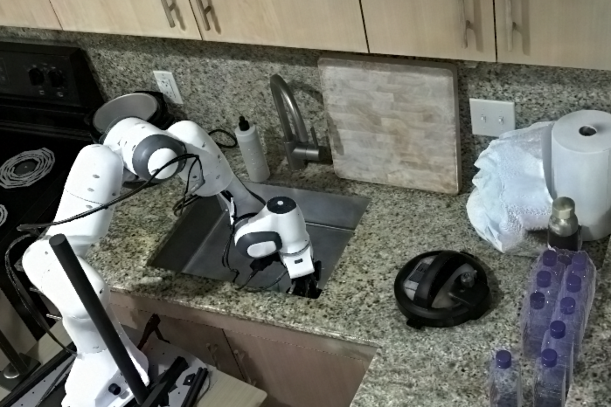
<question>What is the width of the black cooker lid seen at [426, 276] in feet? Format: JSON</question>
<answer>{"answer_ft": 0.7}</answer>
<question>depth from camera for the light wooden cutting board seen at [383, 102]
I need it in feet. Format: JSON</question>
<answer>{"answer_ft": 7.2}</answer>
